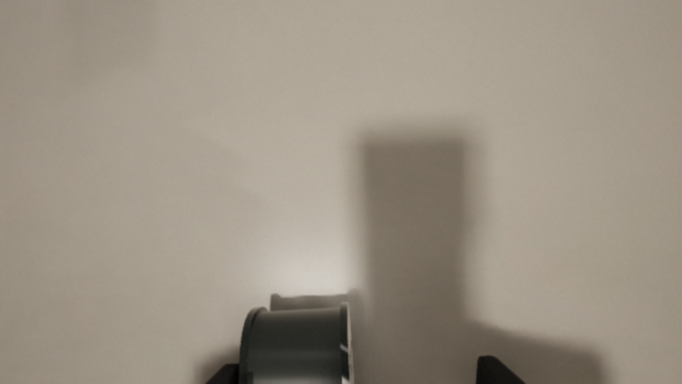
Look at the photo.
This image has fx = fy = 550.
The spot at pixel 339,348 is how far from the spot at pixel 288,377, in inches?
0.4
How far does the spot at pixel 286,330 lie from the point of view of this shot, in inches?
4.1
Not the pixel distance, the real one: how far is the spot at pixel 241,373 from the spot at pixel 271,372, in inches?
0.2
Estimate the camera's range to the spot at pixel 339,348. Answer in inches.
4.0
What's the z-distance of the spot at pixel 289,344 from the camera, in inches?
4.0
